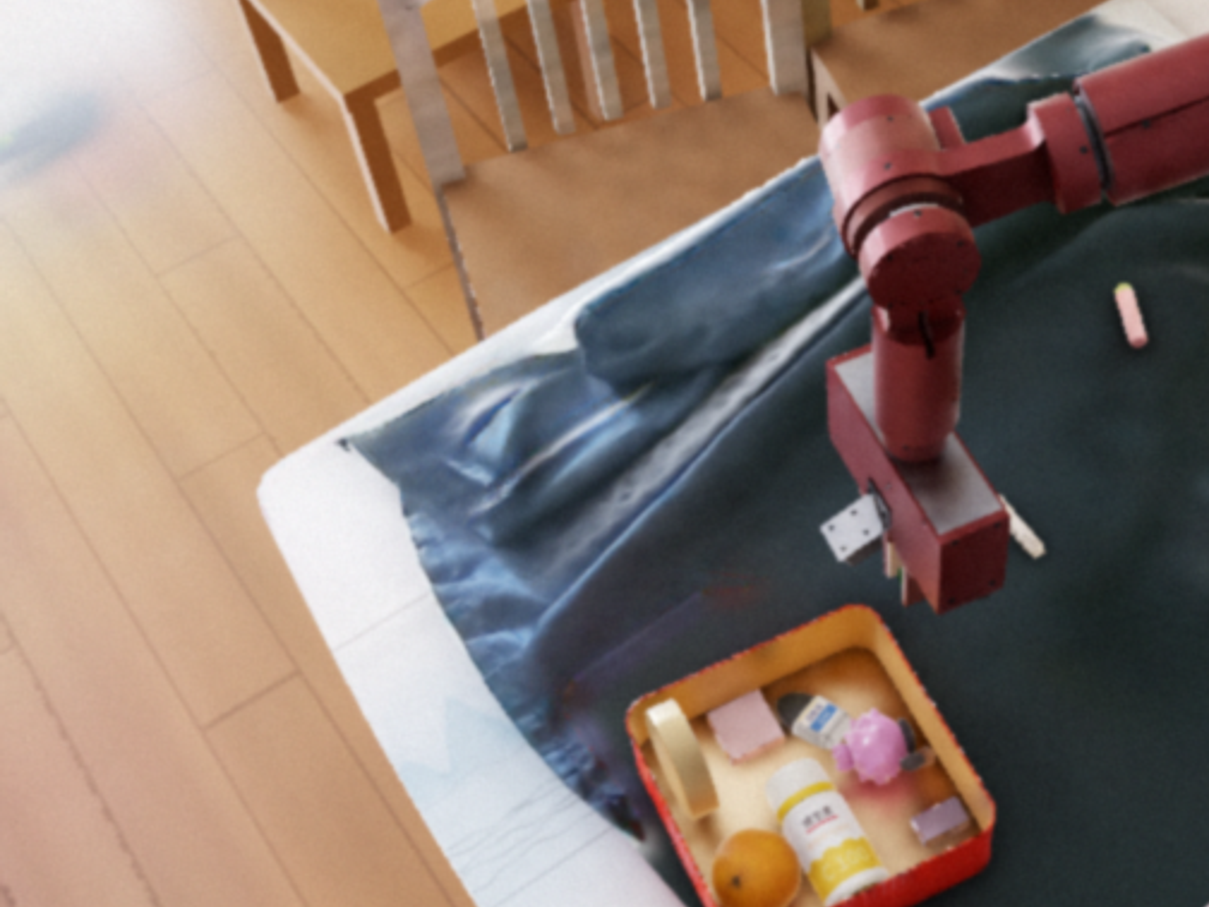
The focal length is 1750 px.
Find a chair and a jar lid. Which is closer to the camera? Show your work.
Chair: at (586, 209), depth: about 178.3 cm
Jar lid: at (675, 733), depth: about 104.7 cm
Compare the depths: 104.7 < 178.3
Closer to the camera: jar lid
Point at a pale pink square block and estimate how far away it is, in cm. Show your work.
Location: (754, 721)
Opposite edges: (718, 741), (772, 714)
Size in the image = sqrt((772 - 718)^2 + (741 - 714)^2) = 60 px
Actual size: about 3.9 cm
Distance from the camera = focal length * actual size / size in the image = 1750 * 3.9 / 60 = 113.8 cm
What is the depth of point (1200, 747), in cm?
110.8
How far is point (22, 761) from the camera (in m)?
1.95
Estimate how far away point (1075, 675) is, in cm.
114.4
